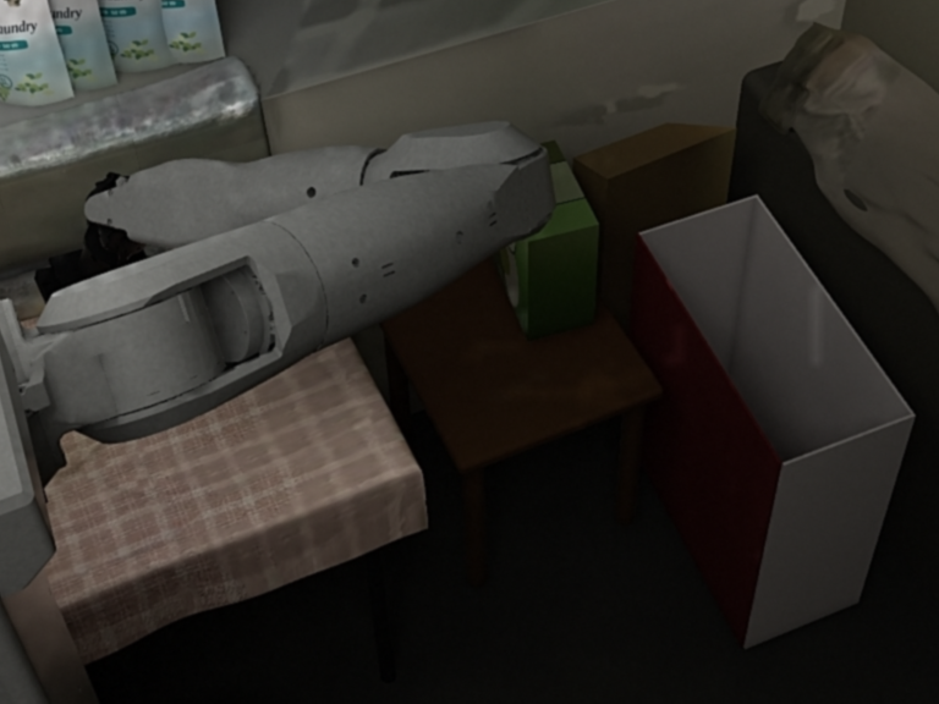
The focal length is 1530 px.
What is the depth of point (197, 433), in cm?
179.6
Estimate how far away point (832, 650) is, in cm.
219.9
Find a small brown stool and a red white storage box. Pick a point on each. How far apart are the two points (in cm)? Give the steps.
Small brown stool: pixel (558, 395), depth: about 209.8 cm
Red white storage box: pixel (752, 460), depth: about 195.8 cm
Gap in the image plane: about 25.3 cm
Depth gap = 209.8 - 195.8 = 14.0 cm
Distance = sqrt(gap in the image plane^2 + depth gap^2) = sqrt(25.3^2 + 14.0^2) = 28.9 cm
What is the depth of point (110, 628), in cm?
171.3
